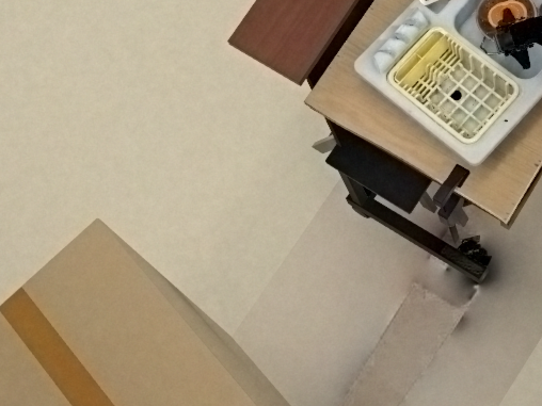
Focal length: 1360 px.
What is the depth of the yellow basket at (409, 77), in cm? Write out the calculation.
Real span ~ 18.5 cm
Edges: (410, 50), (497, 119)
Span in the image = sqrt((497 - 410)**2 + (119 - 50)**2) = 111 px
Depth = focal length * real span / span in the image = 1360 * 18.5 / 111 = 226.7 cm
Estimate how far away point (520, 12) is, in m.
2.26
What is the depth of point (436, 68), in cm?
223.8
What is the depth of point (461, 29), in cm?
231.2
